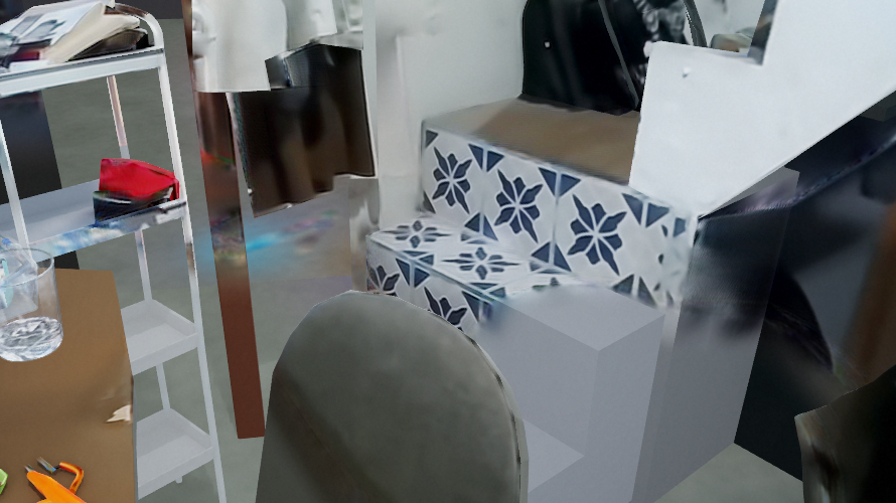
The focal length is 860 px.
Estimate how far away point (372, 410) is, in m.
1.023
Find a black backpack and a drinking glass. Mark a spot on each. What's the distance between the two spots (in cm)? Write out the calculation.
Black backpack: at (584, 52), depth ~ 190.4 cm
Drinking glass: at (21, 297), depth ~ 87.4 cm
Offset across the image ~ 93.3 cm
Depth offset = 190.4 - 87.4 = 103.0 cm
Straight-line distance = sqrt(offset across the image**2 + depth offset**2) = sqrt(93.3**2 + 103.0**2) = 139.0 cm
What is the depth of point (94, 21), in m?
1.232
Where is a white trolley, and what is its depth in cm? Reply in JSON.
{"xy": [164, 451], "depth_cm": 166.5}
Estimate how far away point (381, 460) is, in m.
1.015
